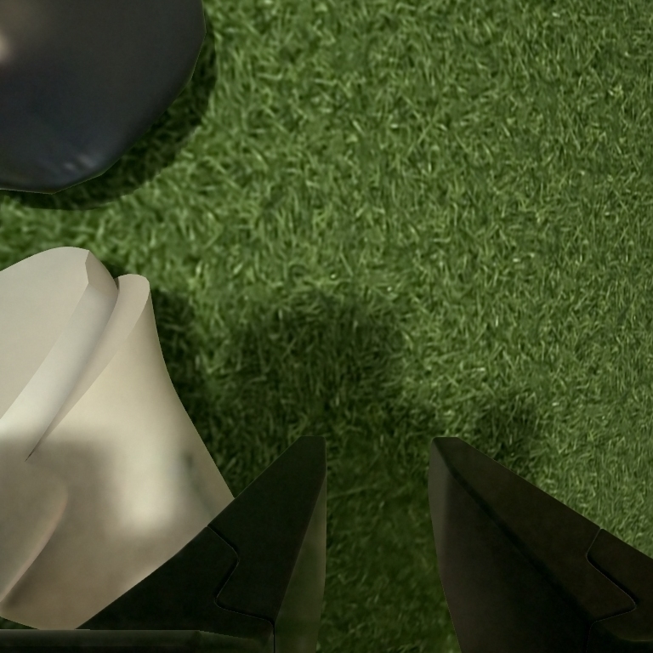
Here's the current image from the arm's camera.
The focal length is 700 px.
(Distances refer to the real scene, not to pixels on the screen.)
point (x=128, y=327)–point (x=67, y=63) distance ... 75 millimetres
point (x=320, y=501) z-depth ... 87 millimetres
point (x=70, y=357) vs point (x=305, y=605) depth delta ... 91 millimetres
depth to point (x=49, y=322) ... 174 millimetres
Euclidean point (x=305, y=605)–point (x=320, y=501) ... 14 millimetres
point (x=67, y=63) depth estimate ... 186 millimetres
depth to point (x=128, y=327) ... 169 millimetres
